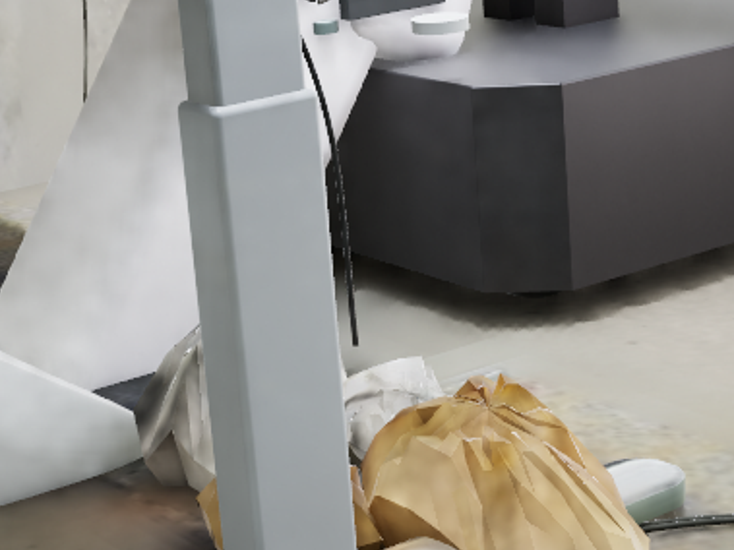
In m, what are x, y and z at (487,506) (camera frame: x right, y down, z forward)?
(0.086, 0.166, 1.468)

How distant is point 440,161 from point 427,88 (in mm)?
75

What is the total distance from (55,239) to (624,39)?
0.630m

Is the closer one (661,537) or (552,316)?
(661,537)

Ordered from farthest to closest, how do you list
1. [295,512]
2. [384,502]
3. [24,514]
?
[24,514], [384,502], [295,512]

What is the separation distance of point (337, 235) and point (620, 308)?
0.338 metres

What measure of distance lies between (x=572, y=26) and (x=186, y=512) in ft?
2.787

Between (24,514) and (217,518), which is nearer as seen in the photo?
(217,518)

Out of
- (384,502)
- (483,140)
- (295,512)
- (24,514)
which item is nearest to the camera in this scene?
(295,512)

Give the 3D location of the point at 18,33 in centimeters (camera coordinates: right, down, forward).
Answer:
(-47.1, -32.6, 276.9)

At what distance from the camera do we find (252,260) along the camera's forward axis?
1297 mm

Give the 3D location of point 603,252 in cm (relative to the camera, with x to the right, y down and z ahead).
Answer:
(23.5, -2.2, 203.8)

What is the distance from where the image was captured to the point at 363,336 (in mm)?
2064

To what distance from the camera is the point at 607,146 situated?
2.015 m

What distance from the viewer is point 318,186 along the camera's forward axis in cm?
131.7

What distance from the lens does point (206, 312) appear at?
4.353ft

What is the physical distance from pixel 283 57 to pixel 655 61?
2.698 ft

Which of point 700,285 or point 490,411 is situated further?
point 700,285

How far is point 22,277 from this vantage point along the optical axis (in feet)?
6.780

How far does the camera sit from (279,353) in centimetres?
132.3

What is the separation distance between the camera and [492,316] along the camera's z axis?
6.862ft

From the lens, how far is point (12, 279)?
2.079 meters

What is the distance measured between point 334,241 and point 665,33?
0.421m
